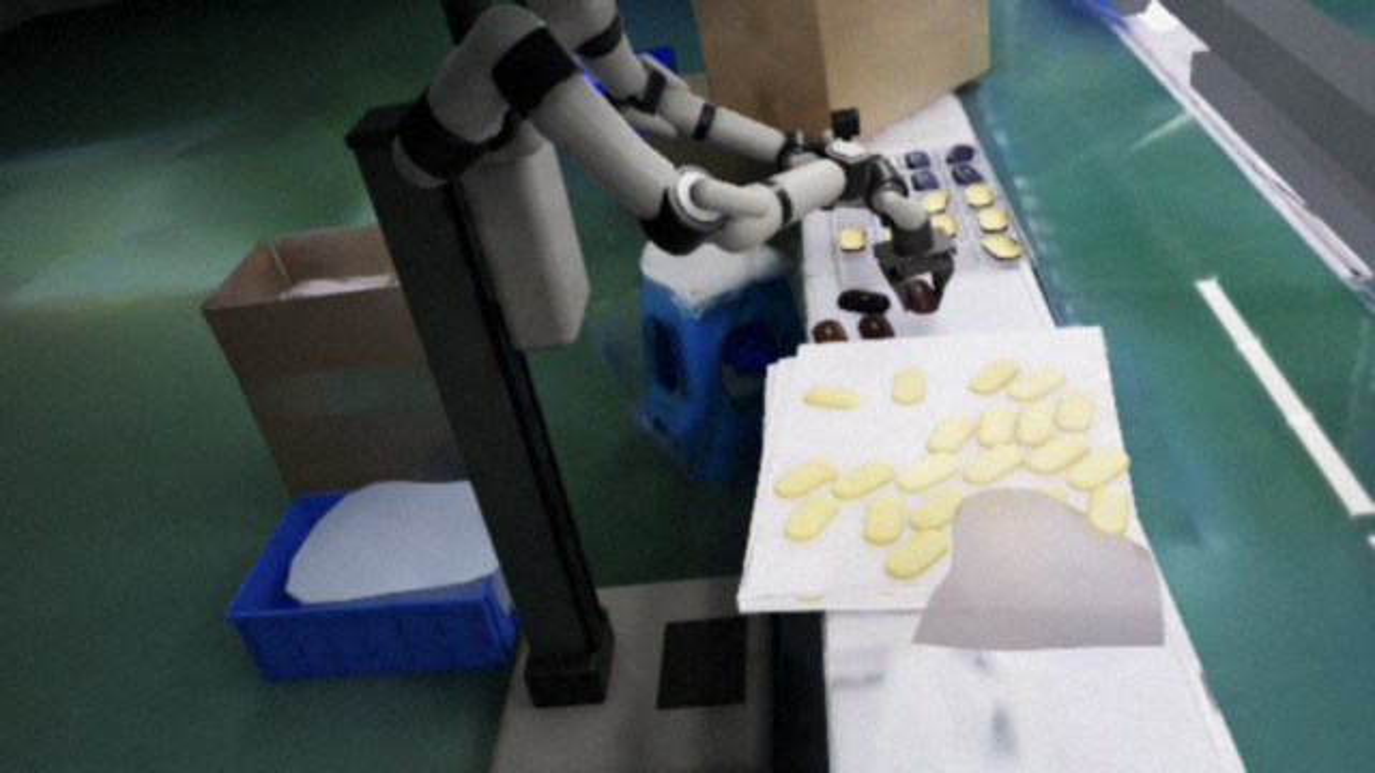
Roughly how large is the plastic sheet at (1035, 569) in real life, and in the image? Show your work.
Real size ≈ 19.9 cm
Endpoints: (949, 569), (1155, 569)
Apparent size = 1155 - 949 = 206 px
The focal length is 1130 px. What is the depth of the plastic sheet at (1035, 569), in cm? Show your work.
Distance from the camera = focal length · real size / apparent size = 1130 · 19.9 / 206 = 109.2 cm
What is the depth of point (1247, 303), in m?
1.550
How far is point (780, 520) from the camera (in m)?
1.291
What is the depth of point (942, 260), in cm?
153.0
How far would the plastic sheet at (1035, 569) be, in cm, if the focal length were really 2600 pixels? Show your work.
Distance from the camera = focal length · real size / apparent size = 2600 · 19.9 / 206 = 251.2 cm
